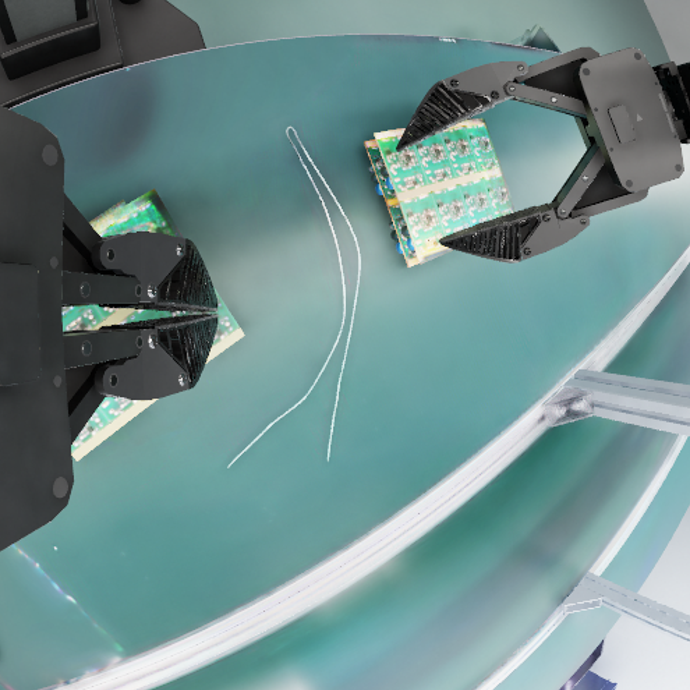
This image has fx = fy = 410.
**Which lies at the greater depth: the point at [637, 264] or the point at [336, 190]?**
The point at [637, 264].

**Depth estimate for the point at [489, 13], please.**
134 cm.

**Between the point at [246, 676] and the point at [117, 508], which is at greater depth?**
The point at [246, 676].

